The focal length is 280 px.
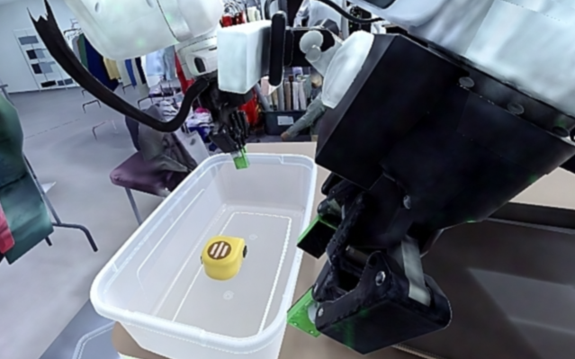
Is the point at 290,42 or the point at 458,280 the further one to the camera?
the point at 458,280

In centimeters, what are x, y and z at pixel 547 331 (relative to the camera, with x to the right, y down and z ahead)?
(25.7, 15.1, 34.7)

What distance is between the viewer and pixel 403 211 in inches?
5.37

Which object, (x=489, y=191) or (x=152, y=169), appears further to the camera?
(x=152, y=169)

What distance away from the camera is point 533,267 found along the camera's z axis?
1.361 ft

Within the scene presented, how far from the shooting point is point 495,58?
97mm

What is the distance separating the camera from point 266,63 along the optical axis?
0.464 feet

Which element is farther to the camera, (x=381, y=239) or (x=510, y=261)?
(x=510, y=261)

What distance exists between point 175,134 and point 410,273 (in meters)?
1.470

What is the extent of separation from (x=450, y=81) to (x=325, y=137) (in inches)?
2.13

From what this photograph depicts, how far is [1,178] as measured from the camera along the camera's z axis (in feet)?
3.157

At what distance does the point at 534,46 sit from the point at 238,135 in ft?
1.391

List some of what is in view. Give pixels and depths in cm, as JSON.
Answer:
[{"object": "white translucent plastic box", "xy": [168, 312], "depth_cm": 36.5}, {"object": "tape measure", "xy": [217, 265], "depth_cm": 38.4}]

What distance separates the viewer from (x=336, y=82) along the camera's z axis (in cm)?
12.3

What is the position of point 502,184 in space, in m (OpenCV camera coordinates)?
(0.081, 0.000, 0.123)

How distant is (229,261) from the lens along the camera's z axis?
15.30 inches

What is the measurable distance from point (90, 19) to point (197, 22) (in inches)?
4.72

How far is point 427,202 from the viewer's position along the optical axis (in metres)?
0.130
